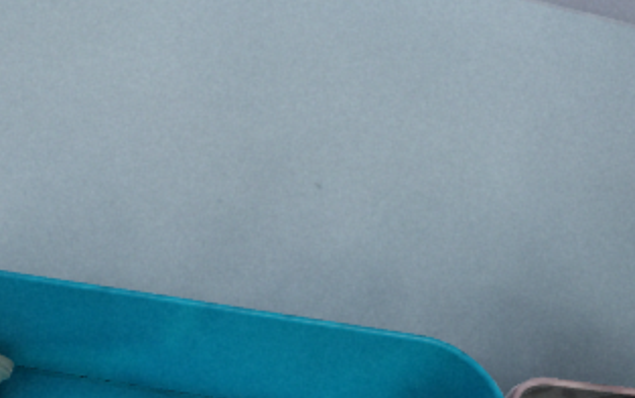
the depth at pixel (431, 348) in inches? Just the number.
7.9
Work out how far pixel (244, 356) is from the camera's viewpoint. In inches, please. Just the number.
8.3
what depth is pixel (199, 323) at
In inches, please. Just the number.
7.7
Tell me the distance from the viewpoint to pixel (59, 342). In inches, please. Just the number.
8.2
depth from camera for pixel (406, 390)
In inches, please. Just the number.
8.7
